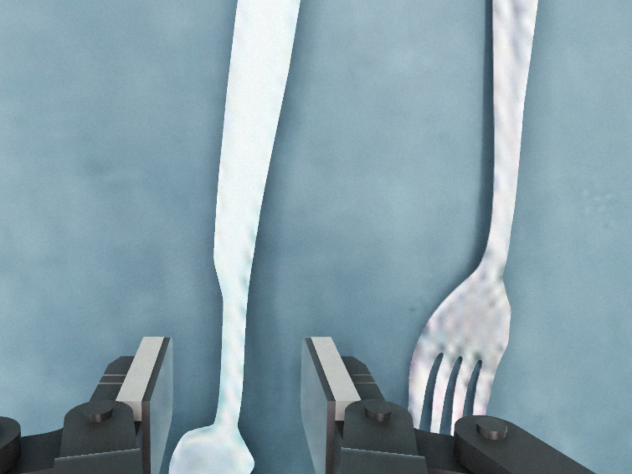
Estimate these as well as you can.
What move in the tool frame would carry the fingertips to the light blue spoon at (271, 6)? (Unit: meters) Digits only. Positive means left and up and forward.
[-0.010, 0.094, 0.034]
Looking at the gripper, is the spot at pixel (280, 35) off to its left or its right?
right
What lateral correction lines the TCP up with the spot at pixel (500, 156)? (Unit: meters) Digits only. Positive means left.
-0.074
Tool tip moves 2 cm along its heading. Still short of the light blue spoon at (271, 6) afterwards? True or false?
True.
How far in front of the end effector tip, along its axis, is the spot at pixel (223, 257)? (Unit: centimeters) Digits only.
3.3
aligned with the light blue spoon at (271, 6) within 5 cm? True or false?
False.
